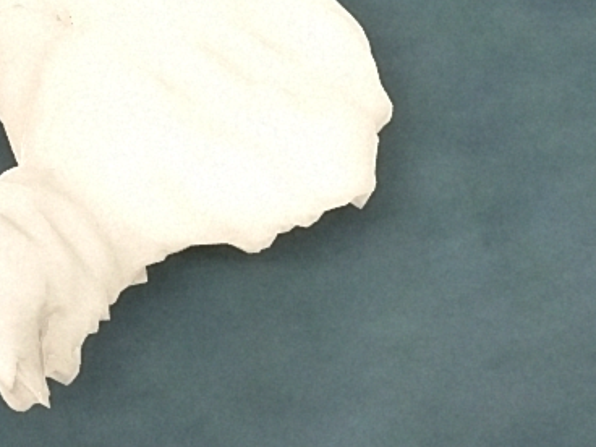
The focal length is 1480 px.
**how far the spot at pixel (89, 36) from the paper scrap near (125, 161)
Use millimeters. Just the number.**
25

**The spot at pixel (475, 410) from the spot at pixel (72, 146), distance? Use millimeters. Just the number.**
78

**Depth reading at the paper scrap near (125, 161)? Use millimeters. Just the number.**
226

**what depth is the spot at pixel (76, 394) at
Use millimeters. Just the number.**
243

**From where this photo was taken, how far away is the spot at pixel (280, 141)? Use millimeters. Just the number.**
230

